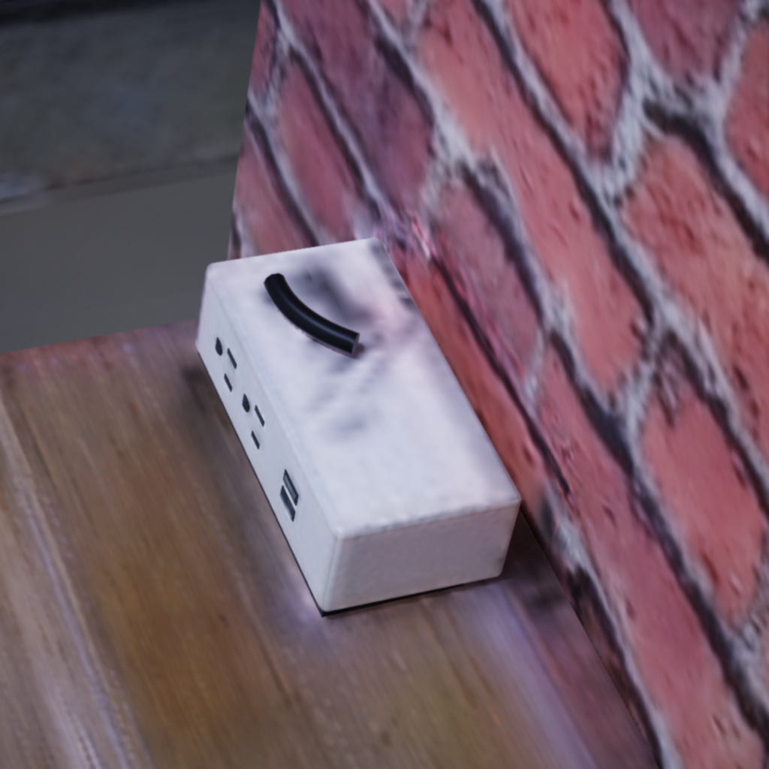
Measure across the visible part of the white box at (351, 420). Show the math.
True size: about 8.2 cm
Edges: (251, 467), (453, 373)
Size in the image = sqrt((453 - 251)^2 + (467 - 373)^2) = 223 px
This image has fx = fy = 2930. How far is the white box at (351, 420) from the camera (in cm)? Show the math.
Distance from the camera = focal length * true size / size in the image = 2930 * 8.2 / 223 = 107.7 cm
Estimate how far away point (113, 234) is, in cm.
242.3
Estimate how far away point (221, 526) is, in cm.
106.5
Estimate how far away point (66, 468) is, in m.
1.075
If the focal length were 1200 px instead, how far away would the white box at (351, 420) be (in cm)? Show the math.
Distance from the camera = focal length * true size / size in the image = 1200 * 8.2 / 223 = 44.1 cm
